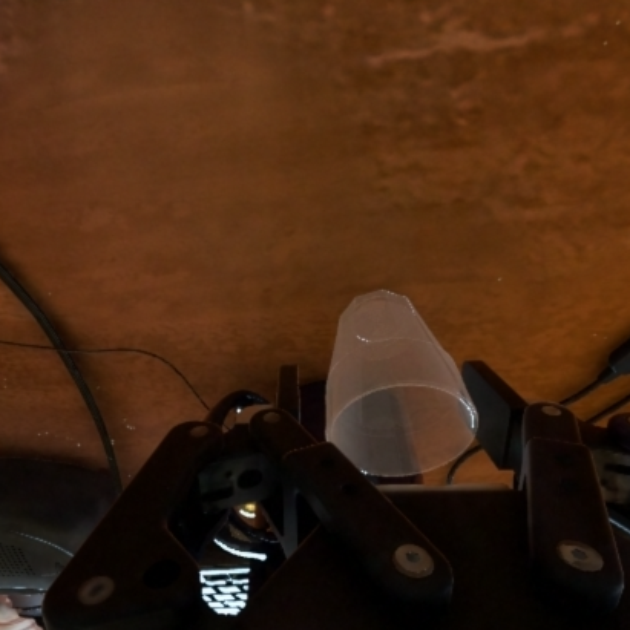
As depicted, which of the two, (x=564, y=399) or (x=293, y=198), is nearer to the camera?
(x=293, y=198)

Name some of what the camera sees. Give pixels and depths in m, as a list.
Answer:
- usb cable [620,360]: 0.213 m
- small clear cup [382,383]: 0.139 m

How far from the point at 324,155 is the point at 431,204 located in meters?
0.044

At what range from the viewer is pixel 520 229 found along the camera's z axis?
0.592ft

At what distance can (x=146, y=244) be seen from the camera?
0.585ft

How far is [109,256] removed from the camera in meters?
0.181

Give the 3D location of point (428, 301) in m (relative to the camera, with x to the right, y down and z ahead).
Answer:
(0.048, -0.005, 0.199)

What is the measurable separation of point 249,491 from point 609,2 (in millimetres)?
169

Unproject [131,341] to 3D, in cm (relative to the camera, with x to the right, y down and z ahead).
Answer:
(-8.7, 1.3, 20.7)

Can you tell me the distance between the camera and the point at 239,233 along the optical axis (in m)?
0.177

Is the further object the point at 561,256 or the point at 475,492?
the point at 561,256

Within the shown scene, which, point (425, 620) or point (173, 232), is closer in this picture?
point (425, 620)

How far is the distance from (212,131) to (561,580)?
152 mm

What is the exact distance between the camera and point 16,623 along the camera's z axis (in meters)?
0.285

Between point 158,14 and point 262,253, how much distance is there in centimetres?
8.2

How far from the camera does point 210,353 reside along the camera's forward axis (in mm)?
213

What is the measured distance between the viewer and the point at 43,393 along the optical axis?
226 millimetres

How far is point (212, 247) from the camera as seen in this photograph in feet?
0.591
